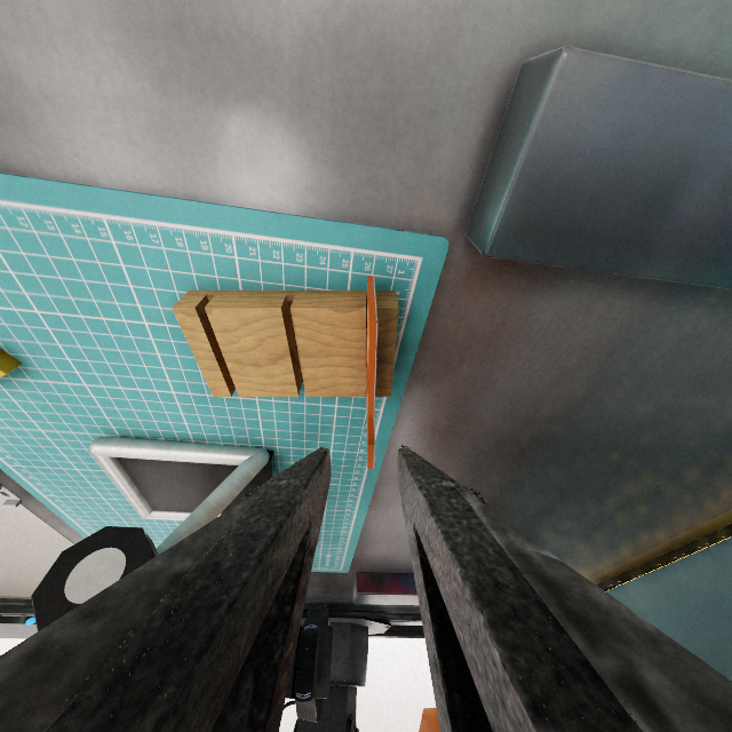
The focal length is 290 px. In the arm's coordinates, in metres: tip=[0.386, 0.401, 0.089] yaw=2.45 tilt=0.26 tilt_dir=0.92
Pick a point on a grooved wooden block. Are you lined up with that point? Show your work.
Grooved wooden block: at (253, 324)
Where the gripper would land: (363, 350)
Offset right in the picture: about -0.048 m
Offset up in the picture: about 0.014 m
Picture right, in the arm's axes = (cos(yaw), sin(yaw)) = (cos(2.45), sin(2.45)) = (-0.770, 0.638)
Picture up, in the arm's axes = (-sin(yaw), cos(yaw)) = (-0.638, -0.770)
Move = offset right * picture right + offset up * picture up = -0.048 * (-0.770, 0.638) + 0.014 * (-0.638, -0.770) = (0.028, -0.041) m
New position = tip + move = (0.386, 0.401) + (0.028, -0.041) = (0.414, 0.360) m
Distance to move = sqrt(0.028^2 + (-0.041)^2) = 0.050 m
Lined up (within 0.02 m)? 0.050 >= 0.02, so no
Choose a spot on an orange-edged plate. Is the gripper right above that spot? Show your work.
Orange-edged plate: at (372, 364)
Where the gripper would land: (363, 350)
Offset right in the picture: about 0.003 m
Offset up in the picture: about 0.014 m (measured parallel to the ground, though from here the point appears below the landing spot)
Picture right, in the arm's axes = (cos(yaw), sin(yaw)) = (cos(2.45), sin(2.45)) = (-0.770, 0.638)
Picture up, in the arm's axes = (-sin(yaw), cos(yaw)) = (-0.638, -0.770)
Move = offset right * picture right + offset up * picture up = 0.003 * (-0.770, 0.638) + 0.014 * (-0.638, -0.770) = (-0.011, -0.009) m
New position = tip + move = (0.386, 0.401) + (-0.011, -0.009) = (0.375, 0.392) m
Distance to move = sqrt((-0.011)^2 + (-0.009)^2) = 0.014 m
Lined up (within 0.02 m)? 0.014 < 0.02, so yes
